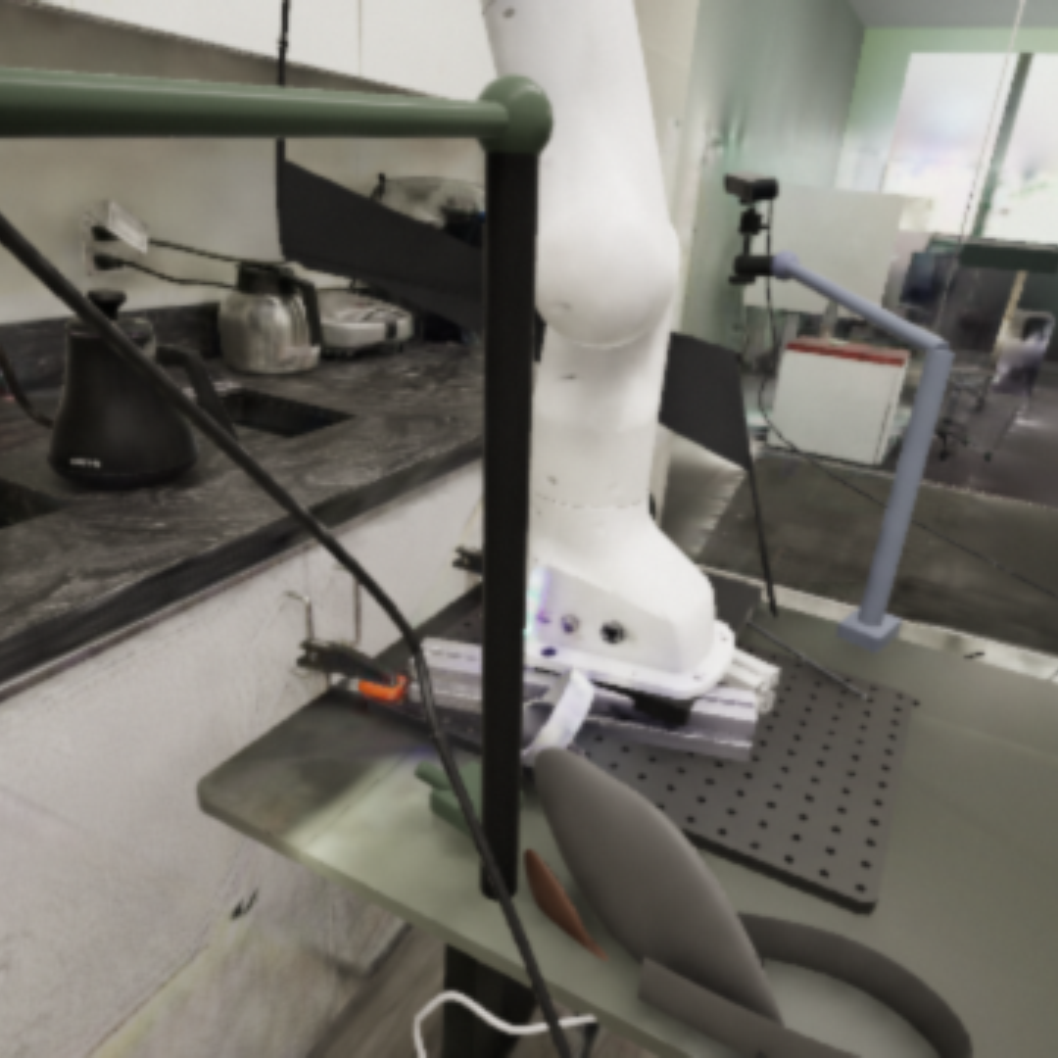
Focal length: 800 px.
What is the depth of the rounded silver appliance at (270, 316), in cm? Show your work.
Physical span: about 16.9 cm
Edge pixels: (270, 270), (270, 375)
Span in the image = 375 - 270 = 105 px
Depth = focal length * physical span / span in the image = 800 * 16.9 / 105 = 128.8 cm
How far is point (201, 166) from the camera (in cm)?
135.1
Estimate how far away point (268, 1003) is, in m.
1.042
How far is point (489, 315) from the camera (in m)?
0.414
